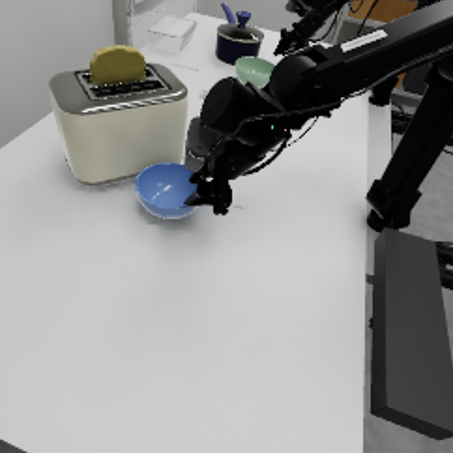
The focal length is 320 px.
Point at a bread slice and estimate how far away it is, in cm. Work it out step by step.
Pixel: (122, 66)
Edges: (89, 66), (143, 59)
Span in the image = sqrt((143 - 89)^2 + (66 - 59)^2) = 54 px
True span: about 9.9 cm
Depth = focal length * true span / span in the image = 320 * 9.9 / 54 = 58.7 cm
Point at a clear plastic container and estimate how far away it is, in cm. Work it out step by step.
Pixel: (169, 29)
Edges: (148, 27), (192, 39)
Span in the image = sqrt((192 - 148)^2 + (39 - 27)^2) = 46 px
True span: about 17.1 cm
Depth = focal length * true span / span in the image = 320 * 17.1 / 46 = 119.0 cm
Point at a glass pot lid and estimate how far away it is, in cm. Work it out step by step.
Pixel: (238, 32)
Edges: (217, 27), (254, 27)
Span in the image = 254 - 217 = 37 px
True span: about 13.1 cm
Depth = focal length * true span / span in the image = 320 * 13.1 / 37 = 113.3 cm
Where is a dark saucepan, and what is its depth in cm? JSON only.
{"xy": [231, 49], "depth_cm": 110.5}
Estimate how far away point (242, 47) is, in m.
1.094
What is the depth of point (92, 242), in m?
0.584
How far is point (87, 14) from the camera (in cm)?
152.0
